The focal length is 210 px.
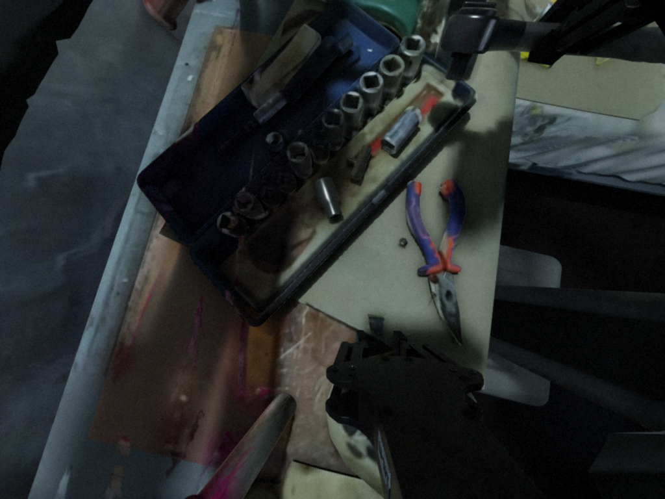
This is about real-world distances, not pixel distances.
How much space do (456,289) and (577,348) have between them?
0.982 ft

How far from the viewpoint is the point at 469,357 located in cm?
22.1

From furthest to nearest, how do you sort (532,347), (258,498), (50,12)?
(532,347), (258,498), (50,12)

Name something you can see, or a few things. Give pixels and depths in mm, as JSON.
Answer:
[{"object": "long silver socket", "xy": [409, 119], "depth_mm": 211}, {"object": "silver socket wrench", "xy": [468, 36], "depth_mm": 149}, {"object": "black handled driver", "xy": [276, 101], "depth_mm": 234}]

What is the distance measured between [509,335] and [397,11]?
0.603 metres

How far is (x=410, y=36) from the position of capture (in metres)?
0.217

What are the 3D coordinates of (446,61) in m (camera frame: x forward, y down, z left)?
(0.251, -0.223, -0.135)

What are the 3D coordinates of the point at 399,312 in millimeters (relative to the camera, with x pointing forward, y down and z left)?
(226, 68, -71)

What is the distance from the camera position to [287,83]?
9.21 inches

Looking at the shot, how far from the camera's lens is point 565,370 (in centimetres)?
34.9

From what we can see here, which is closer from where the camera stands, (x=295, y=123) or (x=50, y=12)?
(x=50, y=12)

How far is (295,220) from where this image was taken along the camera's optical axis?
0.722 ft

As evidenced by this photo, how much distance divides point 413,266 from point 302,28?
0.975 ft

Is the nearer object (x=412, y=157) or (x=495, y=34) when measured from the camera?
(x=495, y=34)

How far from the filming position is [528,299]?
1.451ft

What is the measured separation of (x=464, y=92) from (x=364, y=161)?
0.458ft

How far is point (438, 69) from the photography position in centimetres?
23.5

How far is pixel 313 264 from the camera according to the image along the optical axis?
0.677ft
